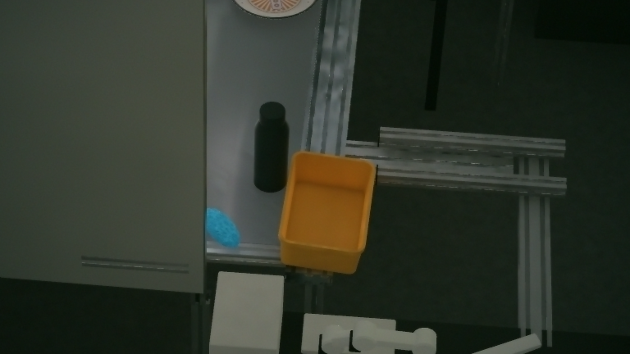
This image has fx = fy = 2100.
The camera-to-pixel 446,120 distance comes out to 5.4 metres.
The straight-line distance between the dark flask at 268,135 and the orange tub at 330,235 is 0.2 metres.
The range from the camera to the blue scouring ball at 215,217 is 4.0 metres.
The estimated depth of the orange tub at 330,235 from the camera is 4.0 metres.
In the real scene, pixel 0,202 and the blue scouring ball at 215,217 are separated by 0.4 metres, point to point.
